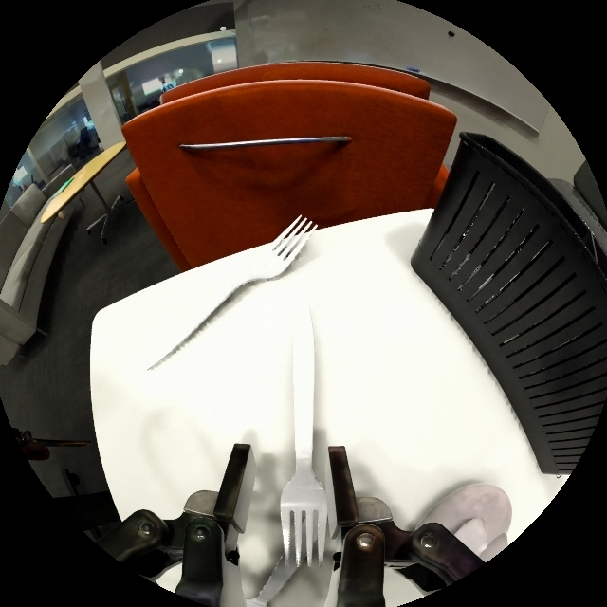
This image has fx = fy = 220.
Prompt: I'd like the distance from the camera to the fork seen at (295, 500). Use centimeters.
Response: ~8.4cm.

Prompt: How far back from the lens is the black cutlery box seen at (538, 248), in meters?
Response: ~0.058m.

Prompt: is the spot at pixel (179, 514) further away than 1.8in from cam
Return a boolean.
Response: True

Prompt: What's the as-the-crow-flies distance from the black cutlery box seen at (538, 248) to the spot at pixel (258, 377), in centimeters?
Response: ~16.8cm.

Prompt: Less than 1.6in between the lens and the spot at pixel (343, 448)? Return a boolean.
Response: False

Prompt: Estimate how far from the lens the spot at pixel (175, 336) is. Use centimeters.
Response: ~12.9cm.

